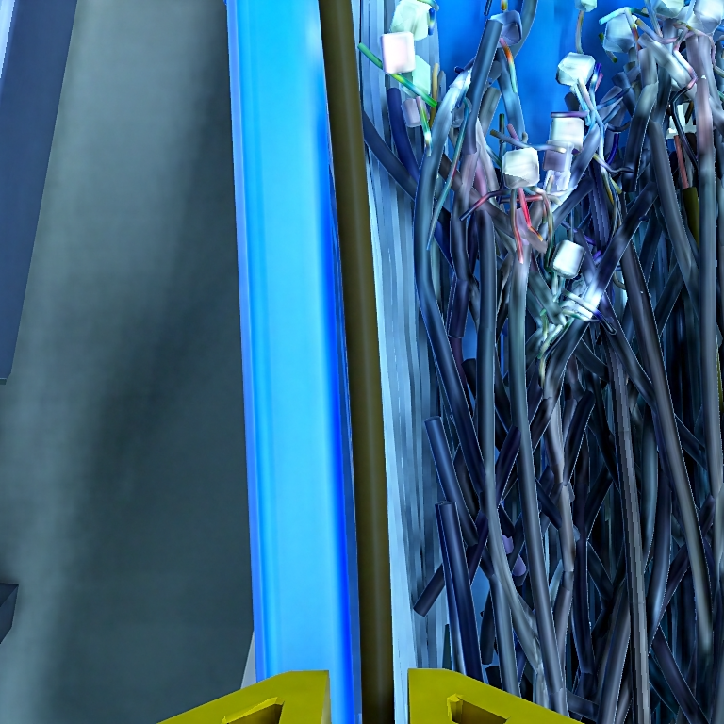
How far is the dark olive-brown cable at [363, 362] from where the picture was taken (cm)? Its depth is about 8.1 cm.
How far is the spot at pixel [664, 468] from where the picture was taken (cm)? Its depth is about 18.7 cm.
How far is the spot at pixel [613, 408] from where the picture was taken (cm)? Its depth is about 18.7 cm.
